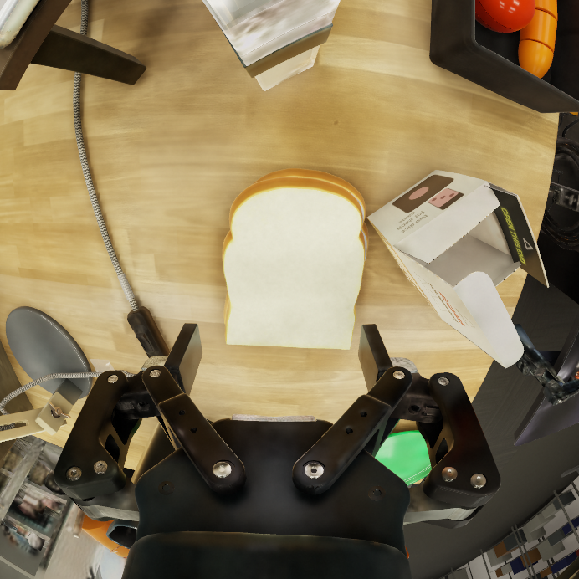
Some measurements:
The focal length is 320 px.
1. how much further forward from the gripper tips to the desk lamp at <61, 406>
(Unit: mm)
50 mm
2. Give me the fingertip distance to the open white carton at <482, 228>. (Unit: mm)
175 mm
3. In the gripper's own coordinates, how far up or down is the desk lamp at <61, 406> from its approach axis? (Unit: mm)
down 172 mm
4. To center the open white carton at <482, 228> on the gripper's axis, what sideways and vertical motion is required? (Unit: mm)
right 158 mm, then up 41 mm
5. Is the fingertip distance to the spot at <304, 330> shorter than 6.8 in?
yes
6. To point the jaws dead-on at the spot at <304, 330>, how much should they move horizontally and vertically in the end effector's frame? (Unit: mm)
right 17 mm, then down 43 mm
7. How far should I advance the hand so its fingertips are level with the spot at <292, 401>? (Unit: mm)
100 mm
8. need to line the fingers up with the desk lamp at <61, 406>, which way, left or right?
left
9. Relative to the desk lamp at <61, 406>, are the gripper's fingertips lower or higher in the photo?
higher
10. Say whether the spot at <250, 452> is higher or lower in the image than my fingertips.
lower
